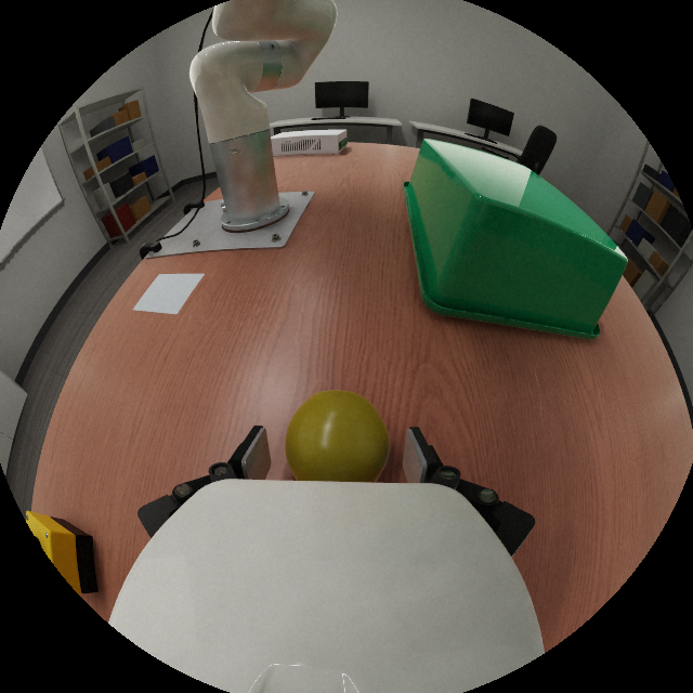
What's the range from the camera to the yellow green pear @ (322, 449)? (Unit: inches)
around 4.8 in
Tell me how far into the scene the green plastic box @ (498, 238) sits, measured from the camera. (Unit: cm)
around 18.8 cm
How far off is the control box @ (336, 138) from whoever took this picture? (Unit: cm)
around 61.8 cm
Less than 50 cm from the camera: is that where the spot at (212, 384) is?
yep
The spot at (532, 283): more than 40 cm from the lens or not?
nope
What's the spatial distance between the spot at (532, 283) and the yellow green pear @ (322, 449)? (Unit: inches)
around 10.2 in
